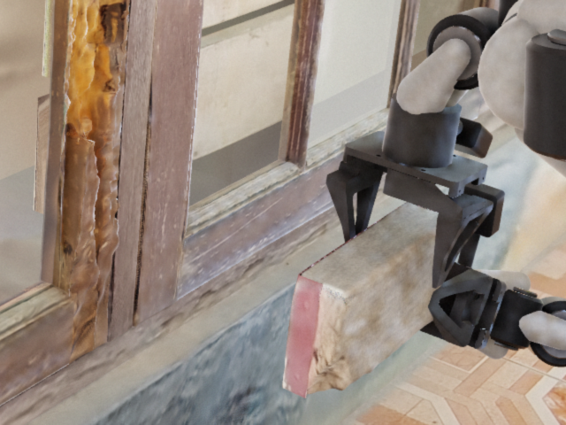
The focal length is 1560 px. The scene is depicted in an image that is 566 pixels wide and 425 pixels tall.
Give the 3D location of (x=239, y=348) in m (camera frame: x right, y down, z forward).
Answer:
(-0.042, 0.130, 1.498)

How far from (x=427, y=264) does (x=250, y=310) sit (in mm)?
264

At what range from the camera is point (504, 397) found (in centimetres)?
186.6

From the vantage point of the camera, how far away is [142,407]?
1.366 m

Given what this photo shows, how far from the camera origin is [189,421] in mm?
1453

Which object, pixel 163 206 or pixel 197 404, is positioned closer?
pixel 163 206

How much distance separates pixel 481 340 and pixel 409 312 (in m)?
0.128

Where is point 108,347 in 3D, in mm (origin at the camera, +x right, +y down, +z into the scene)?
(-151, 117, 1350)

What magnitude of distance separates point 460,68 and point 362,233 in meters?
0.172

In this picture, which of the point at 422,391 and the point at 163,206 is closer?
the point at 163,206

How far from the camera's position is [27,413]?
127.2 centimetres

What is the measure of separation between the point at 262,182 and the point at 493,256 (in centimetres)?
64.4

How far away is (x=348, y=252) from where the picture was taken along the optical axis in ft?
4.053

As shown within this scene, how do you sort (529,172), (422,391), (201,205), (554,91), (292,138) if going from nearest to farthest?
(554,91) < (201,205) < (292,138) < (422,391) < (529,172)

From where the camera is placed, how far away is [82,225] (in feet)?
4.133

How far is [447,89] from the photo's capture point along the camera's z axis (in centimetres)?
119.2

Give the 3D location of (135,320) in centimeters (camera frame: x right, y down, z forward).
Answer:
(-12.9, 9.5, 137.2)

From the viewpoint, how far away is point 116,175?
4.203ft

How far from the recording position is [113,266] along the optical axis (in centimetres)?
131.7

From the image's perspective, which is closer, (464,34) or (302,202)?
(464,34)

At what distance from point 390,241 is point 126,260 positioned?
23.2 centimetres

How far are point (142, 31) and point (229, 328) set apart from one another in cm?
34.1

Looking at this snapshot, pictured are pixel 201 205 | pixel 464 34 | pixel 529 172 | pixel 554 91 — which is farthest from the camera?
pixel 529 172
